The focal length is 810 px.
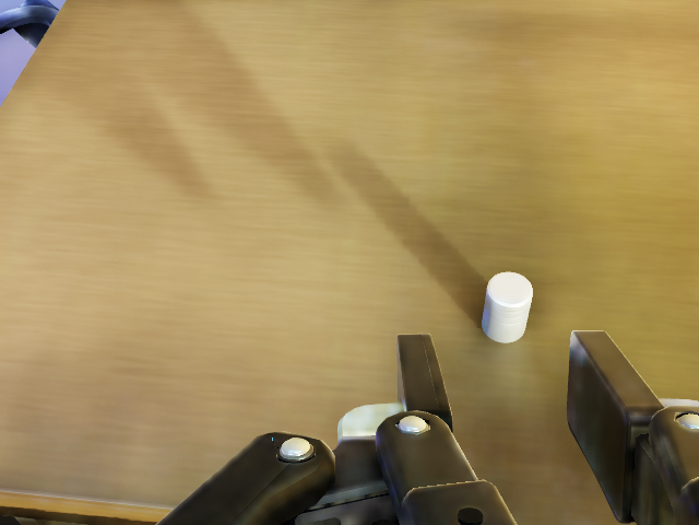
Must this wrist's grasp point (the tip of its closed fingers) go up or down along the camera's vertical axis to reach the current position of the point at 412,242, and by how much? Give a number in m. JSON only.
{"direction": "up", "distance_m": 0.030}

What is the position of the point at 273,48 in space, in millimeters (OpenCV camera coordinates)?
(-28, -78, 296)

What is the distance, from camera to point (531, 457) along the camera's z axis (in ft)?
0.618

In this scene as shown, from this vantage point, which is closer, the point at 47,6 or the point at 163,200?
the point at 163,200

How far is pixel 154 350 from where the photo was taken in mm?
212

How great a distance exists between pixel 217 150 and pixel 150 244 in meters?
0.043

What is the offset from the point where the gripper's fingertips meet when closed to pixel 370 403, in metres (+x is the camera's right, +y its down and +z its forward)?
(-0.027, 0.011, 0.029)

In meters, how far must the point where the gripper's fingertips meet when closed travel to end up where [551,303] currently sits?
0.053

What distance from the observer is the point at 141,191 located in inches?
9.87

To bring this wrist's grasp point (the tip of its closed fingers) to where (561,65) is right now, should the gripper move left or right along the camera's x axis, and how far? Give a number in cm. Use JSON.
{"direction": "right", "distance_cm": 4.2}

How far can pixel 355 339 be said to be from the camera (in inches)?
8.34

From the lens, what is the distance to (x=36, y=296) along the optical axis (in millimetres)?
226

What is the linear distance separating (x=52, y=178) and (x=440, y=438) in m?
0.181

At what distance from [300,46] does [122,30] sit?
0.070 m

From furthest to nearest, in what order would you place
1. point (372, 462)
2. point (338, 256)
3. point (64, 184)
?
point (64, 184), point (338, 256), point (372, 462)

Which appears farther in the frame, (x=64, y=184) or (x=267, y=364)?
(x=64, y=184)

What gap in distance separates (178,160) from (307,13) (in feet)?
0.291

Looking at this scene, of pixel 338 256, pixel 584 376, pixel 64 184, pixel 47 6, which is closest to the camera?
pixel 584 376

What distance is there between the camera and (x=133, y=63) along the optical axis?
0.293m

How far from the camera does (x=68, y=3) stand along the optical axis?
12.62 inches

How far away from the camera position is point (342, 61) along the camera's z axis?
11.38 inches

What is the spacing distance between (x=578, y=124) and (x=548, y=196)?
3.5cm

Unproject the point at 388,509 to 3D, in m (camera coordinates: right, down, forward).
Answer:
(0.006, 0.036, 0.119)

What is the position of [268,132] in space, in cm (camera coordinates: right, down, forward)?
(-2.7, -4.3, 26.6)

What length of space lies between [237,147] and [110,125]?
4.6 centimetres

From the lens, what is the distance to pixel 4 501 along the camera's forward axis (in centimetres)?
19.3

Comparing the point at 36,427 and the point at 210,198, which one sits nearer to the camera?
the point at 36,427
